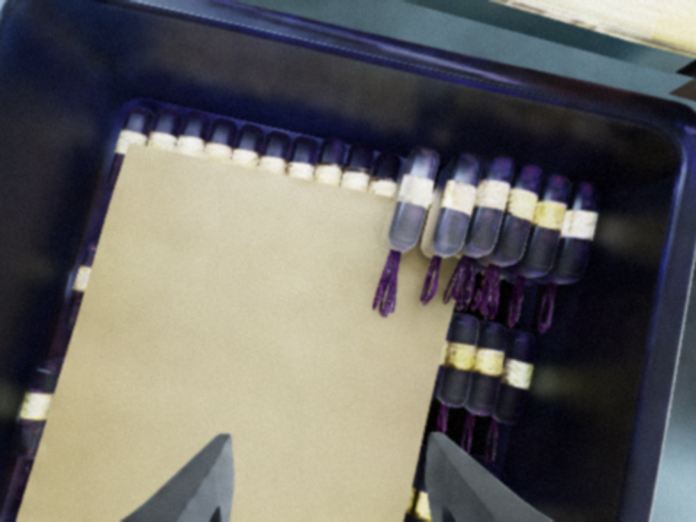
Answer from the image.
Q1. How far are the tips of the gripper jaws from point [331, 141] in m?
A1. 0.376 m

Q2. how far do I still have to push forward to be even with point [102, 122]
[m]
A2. 0.385 m

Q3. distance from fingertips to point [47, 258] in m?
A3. 0.394 m

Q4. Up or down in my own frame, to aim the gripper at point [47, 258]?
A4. down

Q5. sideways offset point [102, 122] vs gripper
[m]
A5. 0.209 m left

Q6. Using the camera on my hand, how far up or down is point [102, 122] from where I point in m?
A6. 0.044 m up

